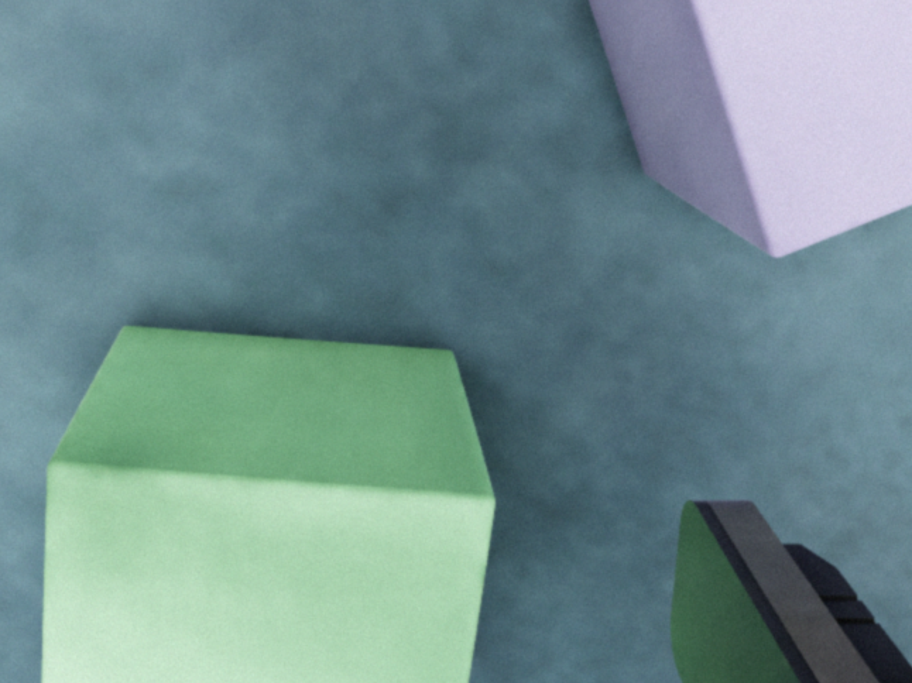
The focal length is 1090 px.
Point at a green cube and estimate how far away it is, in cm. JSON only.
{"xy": [240, 603], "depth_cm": 17.2}
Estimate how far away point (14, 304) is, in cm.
22.6
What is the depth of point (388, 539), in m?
0.17
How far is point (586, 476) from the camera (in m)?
0.24
